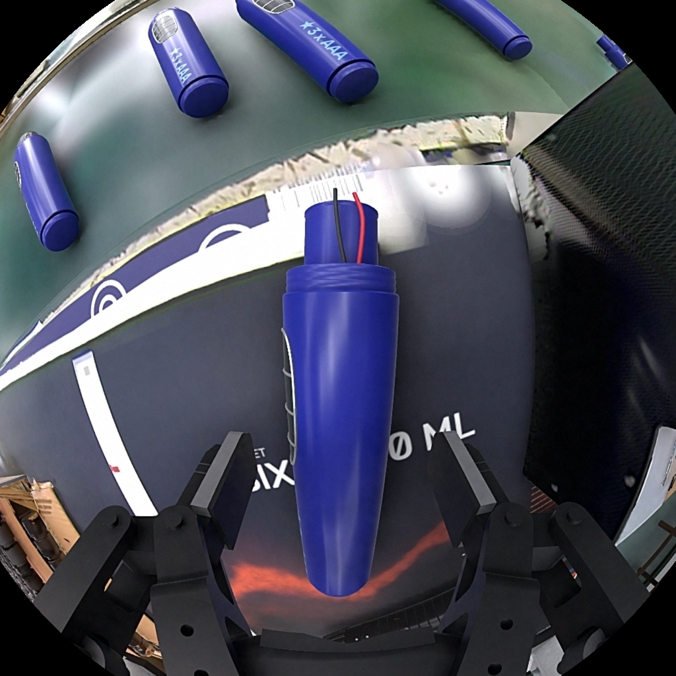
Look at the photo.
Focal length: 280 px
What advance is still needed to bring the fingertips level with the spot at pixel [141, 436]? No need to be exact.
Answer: 2 cm ahead.
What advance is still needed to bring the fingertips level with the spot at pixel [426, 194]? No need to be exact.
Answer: 5 cm ahead.
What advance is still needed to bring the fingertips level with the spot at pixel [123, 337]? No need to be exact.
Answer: 3 cm ahead.
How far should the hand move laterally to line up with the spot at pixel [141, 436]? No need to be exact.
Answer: Around 11 cm to the left.
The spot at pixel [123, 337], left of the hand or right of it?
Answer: Going by the photo, left.
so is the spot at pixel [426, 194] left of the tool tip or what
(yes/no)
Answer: no
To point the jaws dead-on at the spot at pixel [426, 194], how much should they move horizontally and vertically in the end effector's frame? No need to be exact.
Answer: It's 4 cm to the right and 10 cm up.
